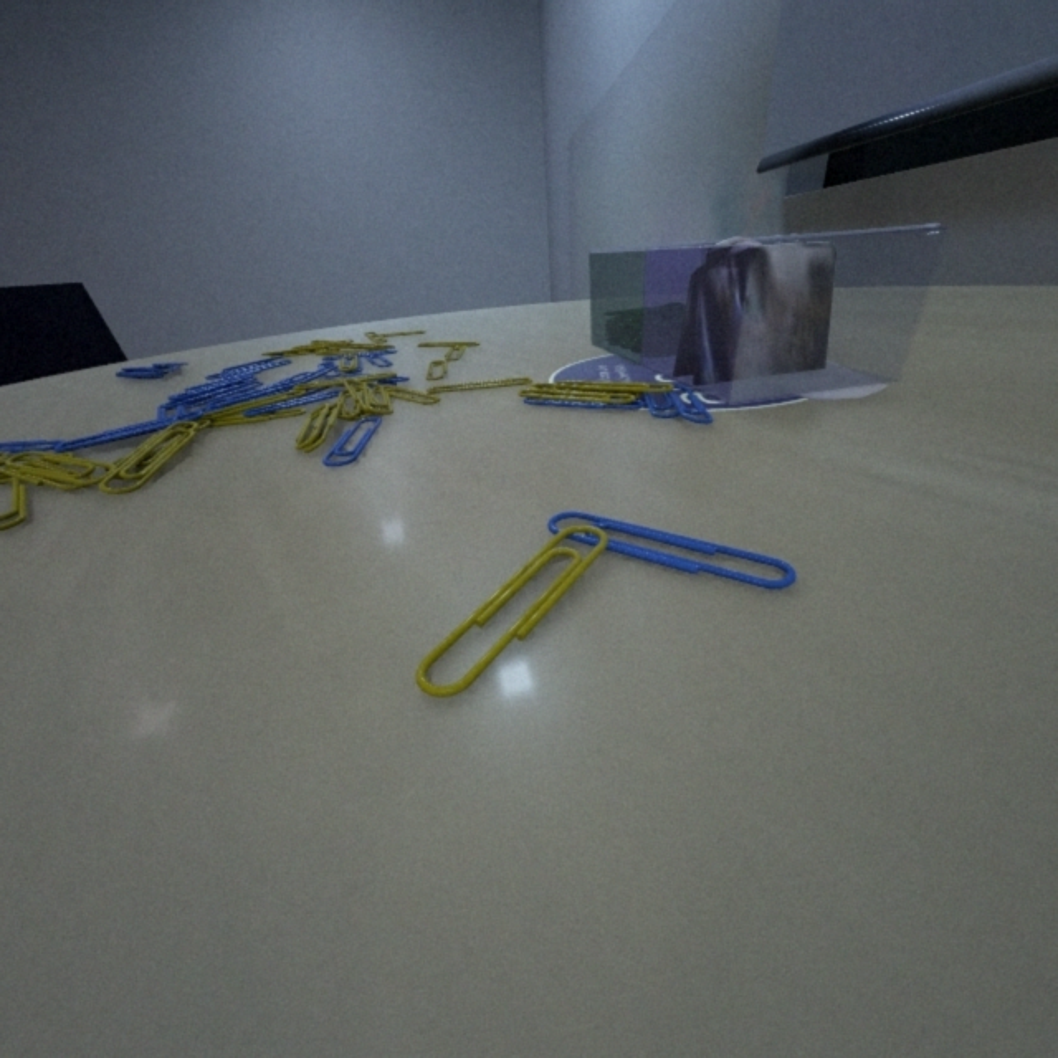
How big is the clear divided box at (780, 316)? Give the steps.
Physical size ≈ 16.5 cm
Endpoints: (590, 330), (925, 307)
Size in the image = √((925 - 590)² + (330 - 307)²) = 336 px
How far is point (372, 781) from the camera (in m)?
0.061
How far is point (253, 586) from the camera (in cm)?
10.1
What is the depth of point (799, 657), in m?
0.074
